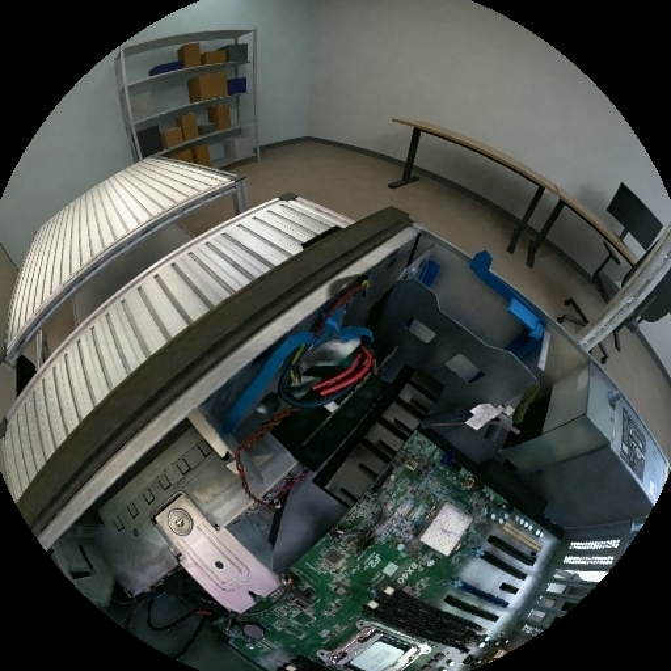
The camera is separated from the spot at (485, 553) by 152 millimeters.
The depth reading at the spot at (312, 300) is 133 millimeters.
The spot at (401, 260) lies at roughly 207 millimeters from the camera.
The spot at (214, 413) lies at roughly 120 millimeters from the camera.
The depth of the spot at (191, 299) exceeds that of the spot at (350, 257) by 187 millimeters.
